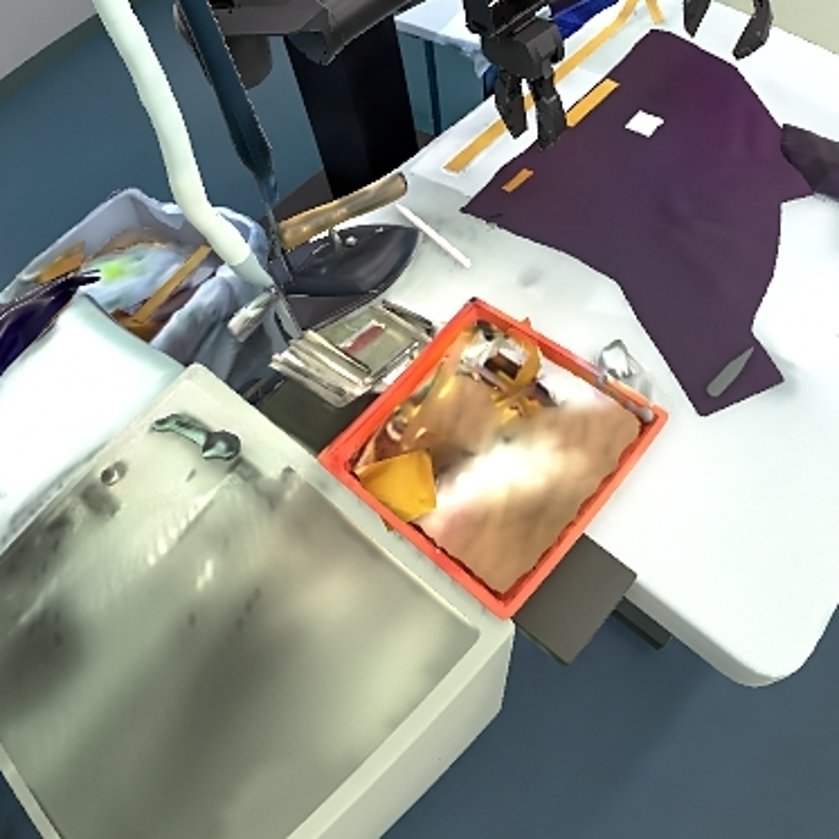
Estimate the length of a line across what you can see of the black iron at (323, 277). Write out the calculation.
Actual size ≈ 13.3 cm
Endpoints: (308, 211), (334, 321)
Apparent size = √((334 − 308)² + (321 − 211)²) = 113 px
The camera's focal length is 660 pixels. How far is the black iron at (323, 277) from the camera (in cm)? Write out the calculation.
Depth = focal length × actual size / apparent size = 660 × 13.3 / 113 = 77.7 cm
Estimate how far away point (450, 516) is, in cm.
61.4
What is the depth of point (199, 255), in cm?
113.0
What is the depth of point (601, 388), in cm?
63.9
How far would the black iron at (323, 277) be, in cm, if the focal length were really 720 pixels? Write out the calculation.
Depth = focal length × actual size / apparent size = 720 × 13.3 / 113 = 84.7 cm
